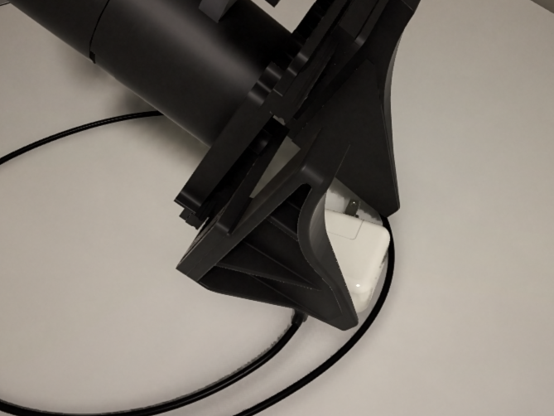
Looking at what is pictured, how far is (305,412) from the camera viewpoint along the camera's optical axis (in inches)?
9.57

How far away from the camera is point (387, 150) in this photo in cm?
26.1

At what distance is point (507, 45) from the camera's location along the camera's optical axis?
43.1 centimetres

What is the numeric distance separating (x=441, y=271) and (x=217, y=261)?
0.147 m

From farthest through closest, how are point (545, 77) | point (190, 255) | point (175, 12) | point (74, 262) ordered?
point (545, 77), point (74, 262), point (190, 255), point (175, 12)

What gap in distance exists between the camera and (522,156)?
34.7 centimetres

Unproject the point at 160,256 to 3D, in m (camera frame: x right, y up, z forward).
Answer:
(-0.068, -0.029, 0.306)

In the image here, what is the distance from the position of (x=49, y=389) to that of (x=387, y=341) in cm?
17.0

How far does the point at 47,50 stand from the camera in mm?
443

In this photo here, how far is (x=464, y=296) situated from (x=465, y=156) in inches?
4.38

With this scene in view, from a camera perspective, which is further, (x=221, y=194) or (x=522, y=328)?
(x=522, y=328)

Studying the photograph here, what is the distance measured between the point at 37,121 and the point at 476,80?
0.330m

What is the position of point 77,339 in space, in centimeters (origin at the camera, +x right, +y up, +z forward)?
(-10.4, -6.9, 27.4)

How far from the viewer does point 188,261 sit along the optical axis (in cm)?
21.1

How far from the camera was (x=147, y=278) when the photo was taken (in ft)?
0.972

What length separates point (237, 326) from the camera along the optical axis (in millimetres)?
274

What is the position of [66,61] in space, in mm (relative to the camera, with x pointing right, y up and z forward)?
(-169, 117, 433)

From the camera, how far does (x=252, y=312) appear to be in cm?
27.9

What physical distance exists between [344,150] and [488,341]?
0.162 meters

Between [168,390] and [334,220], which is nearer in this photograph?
[168,390]

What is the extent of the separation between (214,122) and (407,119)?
0.216 m

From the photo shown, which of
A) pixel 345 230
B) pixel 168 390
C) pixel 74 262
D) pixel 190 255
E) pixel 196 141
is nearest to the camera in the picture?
pixel 190 255
